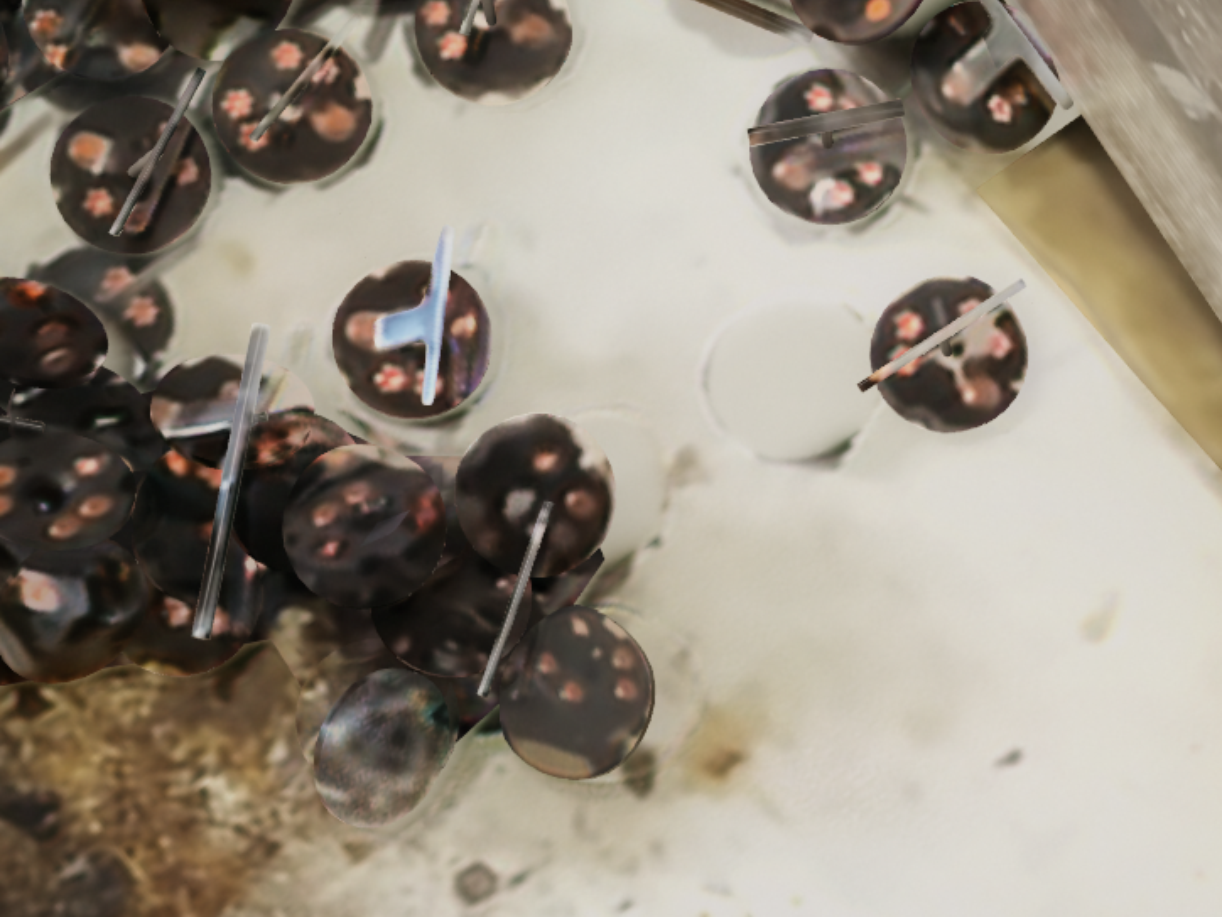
Does the dark round disc at (306, 107) measure less than 1.4 in from side to side? Reply YES or NO.
=> YES
Checking: how far is the dark round disc at (306, 107) from my camera right now, in inches?
=> 34.3 in
